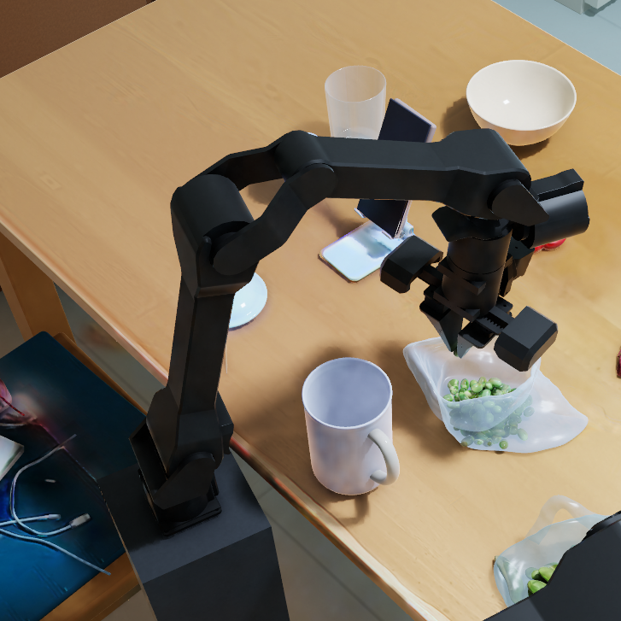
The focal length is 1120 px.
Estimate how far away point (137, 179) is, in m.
1.461
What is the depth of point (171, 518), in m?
1.146
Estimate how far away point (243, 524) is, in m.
1.159
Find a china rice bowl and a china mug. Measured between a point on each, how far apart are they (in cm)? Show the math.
China rice bowl: at (523, 113), depth ≈ 153.0 cm
China mug: at (360, 418), depth ≈ 120.3 cm
Gap in the image plane ≈ 46.5 cm
Depth gap = 153.0 - 120.3 = 32.7 cm
Straight-line distance = √(gap in the image plane² + depth gap²) = √(46.5² + 32.7²) = 56.8 cm
